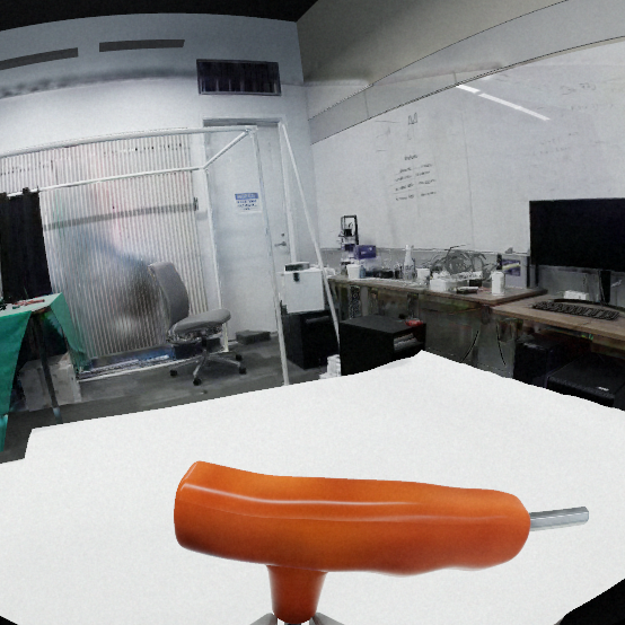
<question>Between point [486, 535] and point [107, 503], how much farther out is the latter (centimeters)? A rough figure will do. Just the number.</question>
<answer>24</answer>
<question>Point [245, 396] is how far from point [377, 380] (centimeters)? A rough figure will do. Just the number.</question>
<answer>19</answer>
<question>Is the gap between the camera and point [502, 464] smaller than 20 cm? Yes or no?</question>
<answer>No.</answer>
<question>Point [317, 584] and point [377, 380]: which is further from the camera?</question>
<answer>point [377, 380]</answer>
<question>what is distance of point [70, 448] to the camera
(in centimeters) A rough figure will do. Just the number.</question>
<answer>41</answer>
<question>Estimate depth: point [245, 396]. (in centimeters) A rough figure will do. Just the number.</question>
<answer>53</answer>
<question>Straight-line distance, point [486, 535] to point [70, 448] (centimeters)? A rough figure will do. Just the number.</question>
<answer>49</answer>
